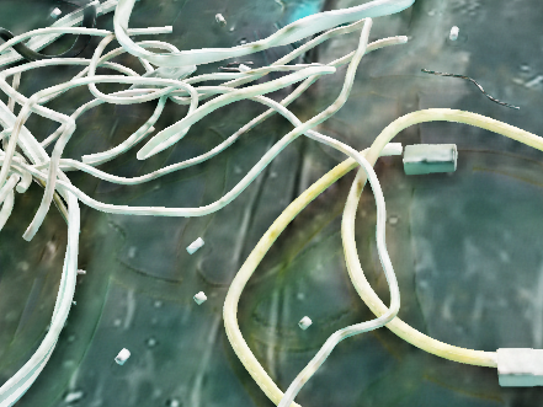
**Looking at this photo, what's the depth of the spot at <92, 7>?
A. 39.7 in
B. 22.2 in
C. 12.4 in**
B. 22.2 in

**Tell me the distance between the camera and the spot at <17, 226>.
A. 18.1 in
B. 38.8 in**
A. 18.1 in

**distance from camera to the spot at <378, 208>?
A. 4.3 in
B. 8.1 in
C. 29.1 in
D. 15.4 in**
D. 15.4 in

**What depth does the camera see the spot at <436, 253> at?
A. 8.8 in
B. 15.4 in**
B. 15.4 in

